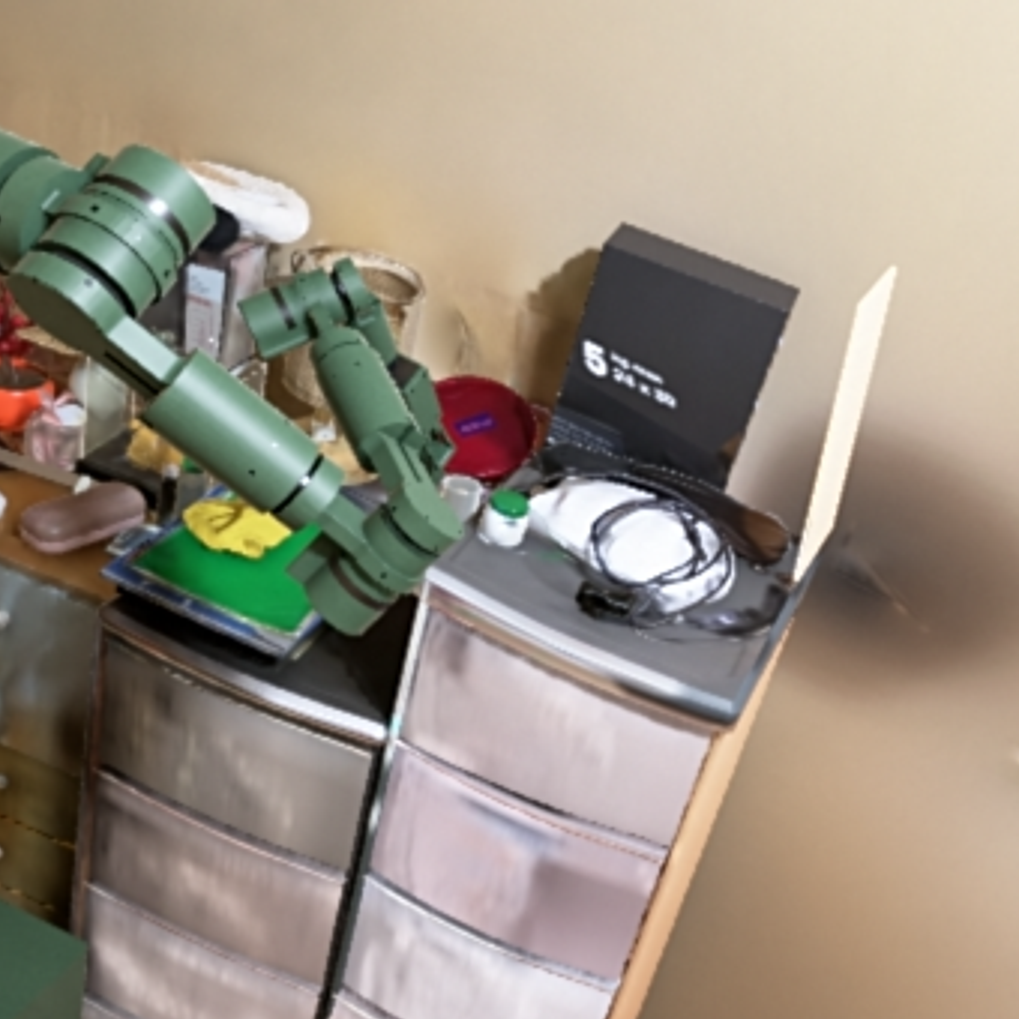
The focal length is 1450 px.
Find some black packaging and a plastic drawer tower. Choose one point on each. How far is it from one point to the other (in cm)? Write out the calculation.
Black packaging: at (669, 331), depth ~ 172.5 cm
Plastic drawer tower: at (531, 750), depth ~ 161.7 cm
Offset in the image plane ~ 51.1 cm
Depth offset = 172.5 - 161.7 = 10.8 cm
Distance = sqrt(offset in the image plane**2 + depth offset**2) = sqrt(51.1**2 + 10.8**2) = 52.2 cm
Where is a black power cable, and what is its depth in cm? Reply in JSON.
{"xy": [615, 600], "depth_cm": 158.5}
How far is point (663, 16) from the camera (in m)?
1.693
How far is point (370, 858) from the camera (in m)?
1.779
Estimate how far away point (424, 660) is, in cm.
160.7
